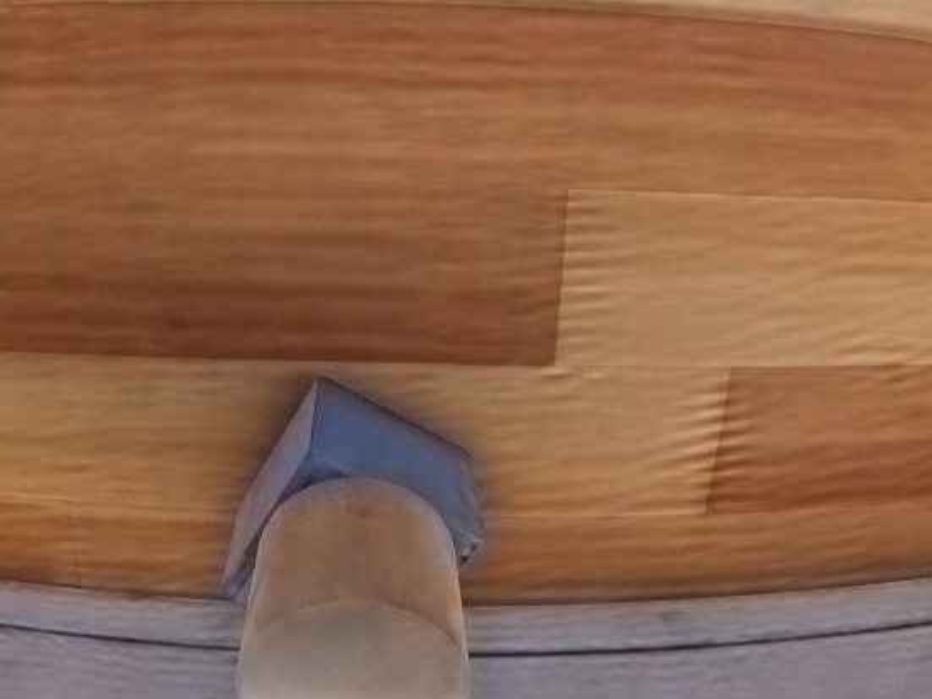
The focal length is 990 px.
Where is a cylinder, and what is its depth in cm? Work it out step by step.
Position in the image: (317, 686)
Opposite edges: (245, 623), (463, 623)
Span in the image = 463 - 245 = 218 px
Physical span ≈ 2.7 cm
Depth = focal length × physical span / span in the image = 990 × 2.7 / 218 = 12.3 cm
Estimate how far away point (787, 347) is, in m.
0.16
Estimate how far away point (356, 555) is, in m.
0.12
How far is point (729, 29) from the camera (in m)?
0.15
